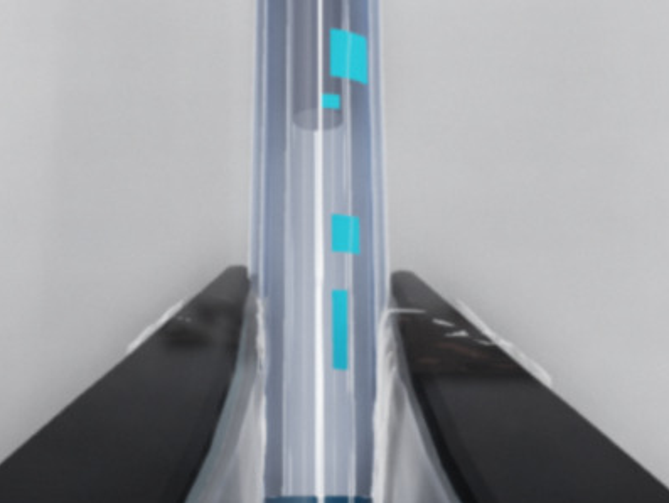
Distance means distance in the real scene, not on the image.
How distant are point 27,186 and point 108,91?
1.2 cm

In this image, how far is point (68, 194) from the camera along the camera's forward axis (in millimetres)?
84

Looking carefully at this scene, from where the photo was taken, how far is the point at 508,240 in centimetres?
8.4

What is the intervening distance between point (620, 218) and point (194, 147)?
0.039m

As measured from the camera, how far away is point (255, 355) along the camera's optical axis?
0.181ft

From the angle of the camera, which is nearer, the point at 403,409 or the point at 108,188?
the point at 403,409

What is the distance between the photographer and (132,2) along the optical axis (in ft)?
0.296

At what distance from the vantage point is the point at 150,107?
0.087m

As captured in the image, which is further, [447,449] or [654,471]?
[654,471]

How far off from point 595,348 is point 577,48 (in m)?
0.029

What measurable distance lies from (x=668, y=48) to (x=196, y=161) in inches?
1.83

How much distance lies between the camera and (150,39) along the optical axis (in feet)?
0.292

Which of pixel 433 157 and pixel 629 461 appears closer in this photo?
pixel 629 461

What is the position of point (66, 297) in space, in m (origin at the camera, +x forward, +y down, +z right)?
(0.080, 0.004, -0.023)

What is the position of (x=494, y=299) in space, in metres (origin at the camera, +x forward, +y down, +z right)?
(0.082, 0.004, 0.014)

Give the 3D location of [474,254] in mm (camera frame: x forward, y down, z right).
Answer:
(83, 0, 12)

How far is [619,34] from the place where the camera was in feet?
0.299

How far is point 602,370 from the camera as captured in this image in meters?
0.080

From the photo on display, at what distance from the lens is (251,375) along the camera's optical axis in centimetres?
5.2
